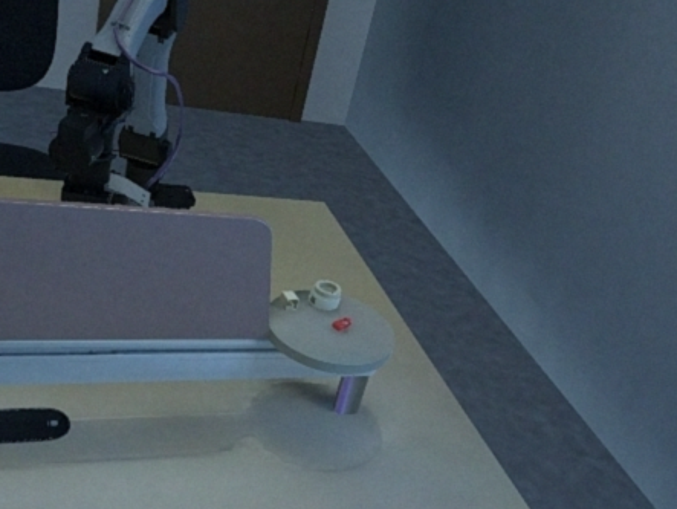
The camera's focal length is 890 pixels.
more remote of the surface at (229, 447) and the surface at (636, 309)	The surface at (636, 309).
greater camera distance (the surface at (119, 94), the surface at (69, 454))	The surface at (119, 94).
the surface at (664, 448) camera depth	8.1ft.
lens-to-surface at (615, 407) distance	8.8ft.
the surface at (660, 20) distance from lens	8.5ft.
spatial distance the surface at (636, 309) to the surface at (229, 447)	5.8ft.
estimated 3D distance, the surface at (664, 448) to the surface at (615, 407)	0.8ft.
